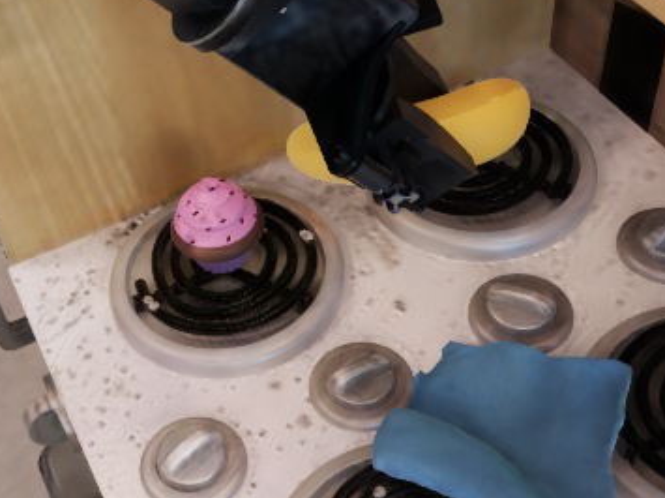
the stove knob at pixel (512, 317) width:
1.4 inches
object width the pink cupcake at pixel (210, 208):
1.8 inches
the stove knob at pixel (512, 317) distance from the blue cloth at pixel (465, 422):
2.6 inches
